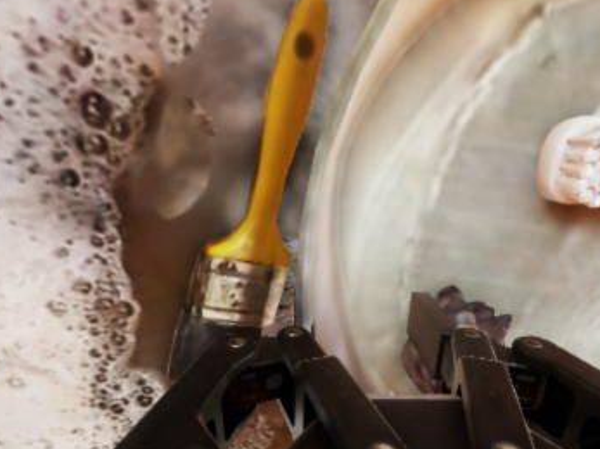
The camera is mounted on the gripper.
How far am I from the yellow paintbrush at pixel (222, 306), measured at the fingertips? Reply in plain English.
8.1 centimetres in a straight line.
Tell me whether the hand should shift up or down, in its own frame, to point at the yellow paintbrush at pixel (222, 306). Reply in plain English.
Move down.
